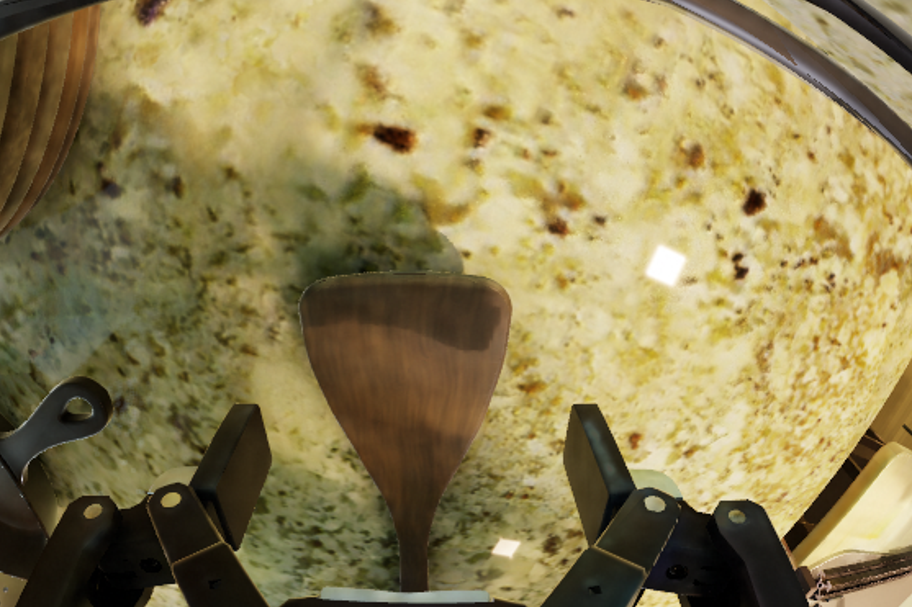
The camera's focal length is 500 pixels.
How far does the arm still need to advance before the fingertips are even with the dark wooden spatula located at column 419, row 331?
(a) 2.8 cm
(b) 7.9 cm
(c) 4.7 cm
(a)
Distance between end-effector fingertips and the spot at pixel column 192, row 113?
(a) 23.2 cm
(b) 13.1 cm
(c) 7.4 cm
(b)
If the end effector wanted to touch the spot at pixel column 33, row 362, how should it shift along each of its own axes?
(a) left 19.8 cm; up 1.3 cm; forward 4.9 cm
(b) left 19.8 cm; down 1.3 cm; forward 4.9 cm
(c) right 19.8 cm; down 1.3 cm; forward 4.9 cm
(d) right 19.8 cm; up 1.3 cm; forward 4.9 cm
(b)
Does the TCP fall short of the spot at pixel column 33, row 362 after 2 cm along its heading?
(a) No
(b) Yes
(b)
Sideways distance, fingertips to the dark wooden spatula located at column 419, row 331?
Right 0.1 cm
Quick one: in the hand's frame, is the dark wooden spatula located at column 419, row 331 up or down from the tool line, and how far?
Up 1.2 cm
